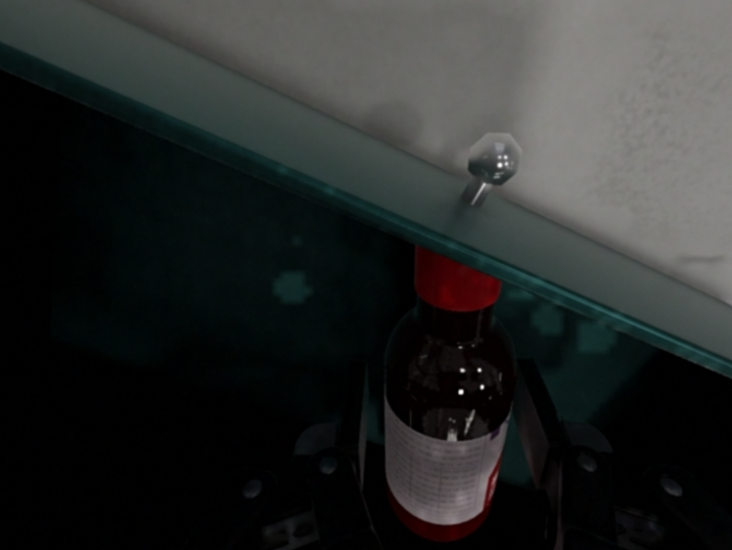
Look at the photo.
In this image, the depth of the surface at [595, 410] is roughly 6 inches.
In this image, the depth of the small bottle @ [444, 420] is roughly 4 inches.
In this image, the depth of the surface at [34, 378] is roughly 6 inches.
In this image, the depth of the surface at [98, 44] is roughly 3 inches.
